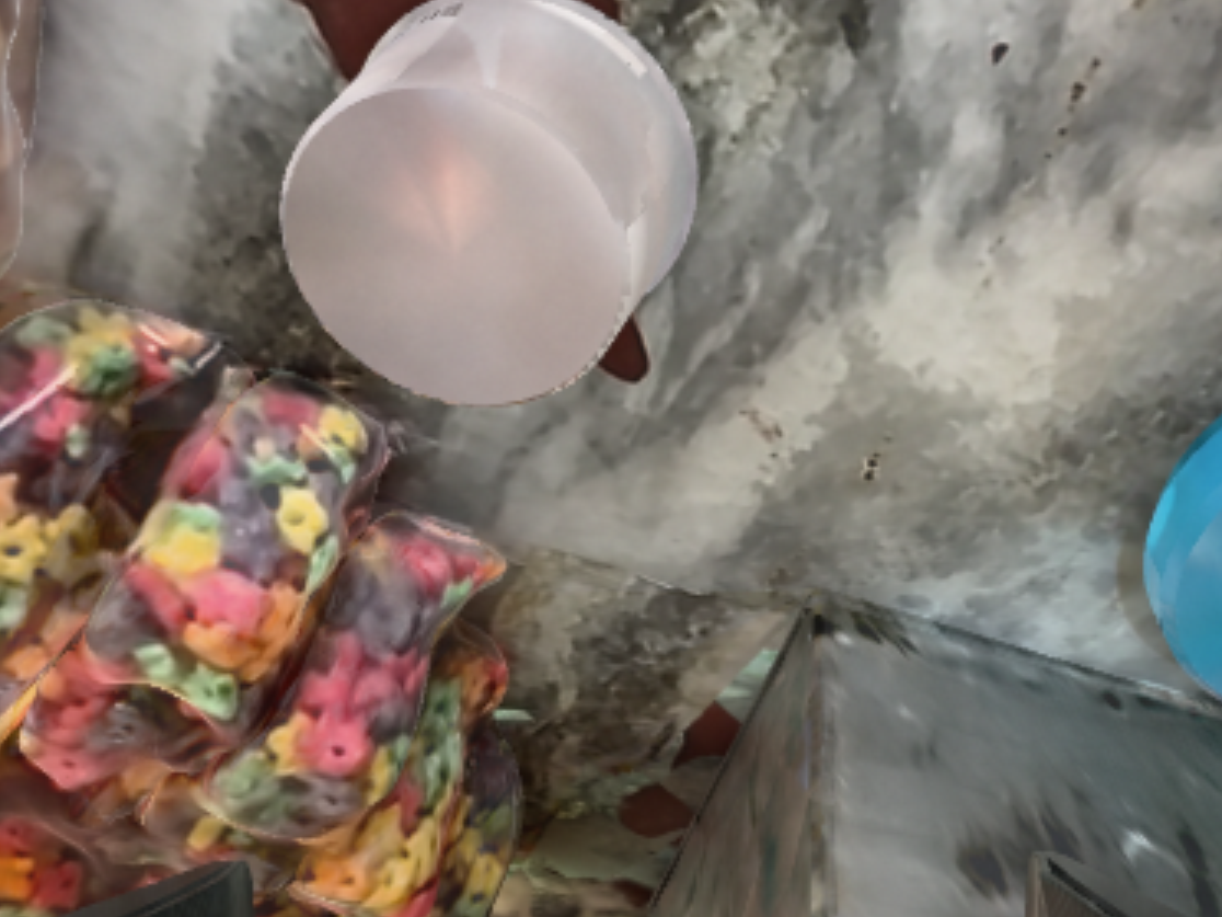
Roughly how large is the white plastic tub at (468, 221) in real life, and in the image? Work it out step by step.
Real span: about 12.0 cm
Opposite edges: (361, 362), (623, 27)
Span in pixels = sqrt((623 - 361)^2 + (362 - 27)^2) = 425 px
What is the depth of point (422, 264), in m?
0.247
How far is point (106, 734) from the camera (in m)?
0.307
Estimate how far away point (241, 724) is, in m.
0.293
